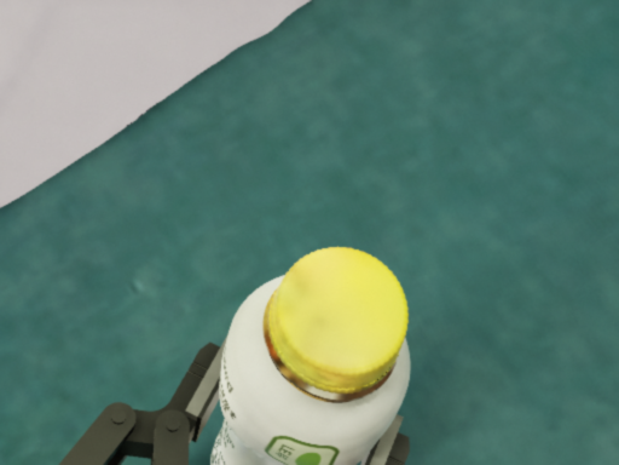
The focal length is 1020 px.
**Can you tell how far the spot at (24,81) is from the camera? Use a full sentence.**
In camera coordinates, the spot at (24,81) has a depth of 570 mm.

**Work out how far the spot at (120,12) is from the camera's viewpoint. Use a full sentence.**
As far as I can tell, the spot at (120,12) is 578 mm from the camera.

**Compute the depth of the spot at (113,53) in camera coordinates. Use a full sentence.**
The spot at (113,53) is at a depth of 572 mm.

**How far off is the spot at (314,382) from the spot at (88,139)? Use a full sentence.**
Going straight from the spot at (88,139) to the spot at (314,382) covers 305 mm.

